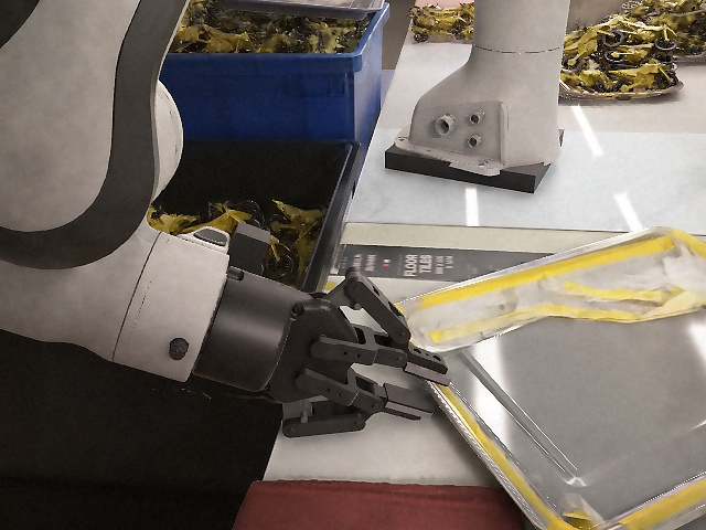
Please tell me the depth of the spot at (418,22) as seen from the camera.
1.519 m.
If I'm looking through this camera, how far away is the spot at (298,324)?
0.401 m.
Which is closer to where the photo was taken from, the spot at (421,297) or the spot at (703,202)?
The spot at (421,297).
